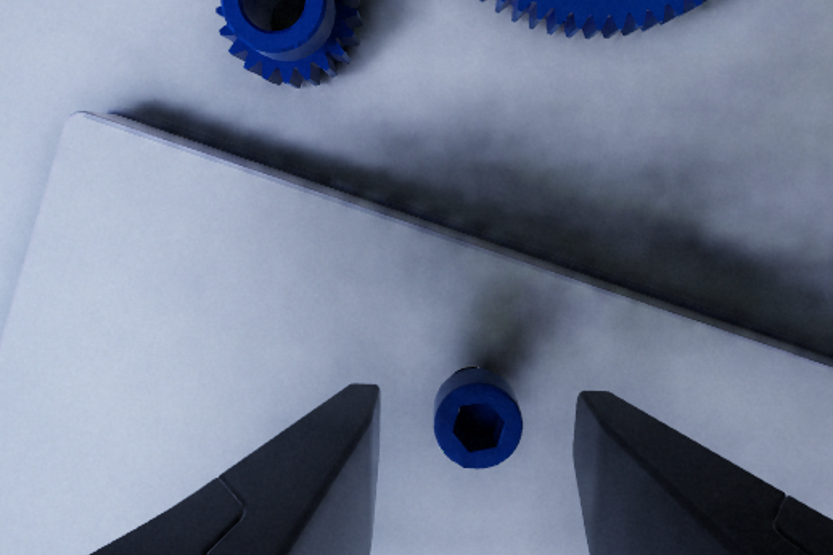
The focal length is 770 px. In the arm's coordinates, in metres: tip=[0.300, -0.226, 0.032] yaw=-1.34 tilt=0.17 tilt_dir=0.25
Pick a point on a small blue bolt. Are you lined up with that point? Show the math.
Small blue bolt: at (484, 427)
Going straight down, the gripper lands at: (473, 407)
Offset right in the image ≈ 0.002 m
Offset up in the image ≈ -0.003 m
Image right, in the arm's axes = (cos(yaw), sin(yaw)) = (cos(-1.34), sin(-1.34)) = (0.229, -0.973)
Image up, in the arm's axes = (-sin(yaw), cos(yaw)) = (0.973, 0.229)
Move = offset right * image right + offset up * image up = 0.002 * (0.229, -0.973) + (-0.003) * (0.973, 0.229) = (-0.002, -0.003) m
Target = tip + move = (0.300, -0.226) + (-0.002, -0.003) = (0.298, -0.229) m
Distance to move = sqrt((-0.002)^2 + (-0.003)^2) = 0.004 m
Lined up (within 0.02 m)? 0.004 < 0.02, so yes
